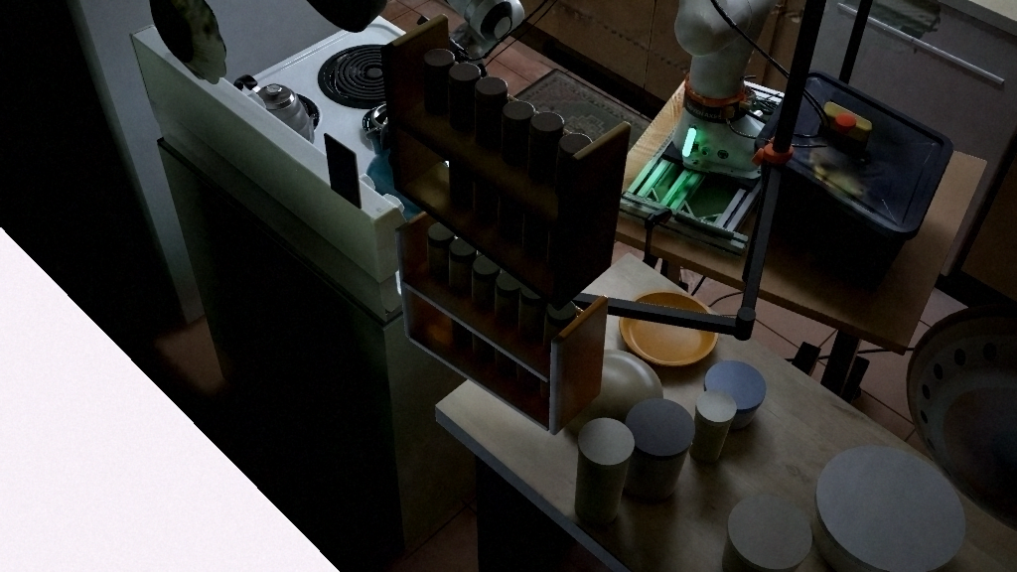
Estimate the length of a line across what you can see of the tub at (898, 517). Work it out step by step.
Actual size ≈ 23.0 cm
Edge pixels: (814, 508), (963, 508)
Size in the image = 963 - 814 = 149 px
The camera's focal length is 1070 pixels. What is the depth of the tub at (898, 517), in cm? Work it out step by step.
Depth = focal length · actual size / size in the image = 1070 · 23.0 / 149 = 165.2 cm
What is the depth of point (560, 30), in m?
3.851
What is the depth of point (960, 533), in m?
1.612
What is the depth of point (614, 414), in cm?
178.7
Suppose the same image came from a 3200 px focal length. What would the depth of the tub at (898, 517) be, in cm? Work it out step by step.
Depth = focal length · actual size / size in the image = 3200 · 23.0 / 149 = 494.0 cm
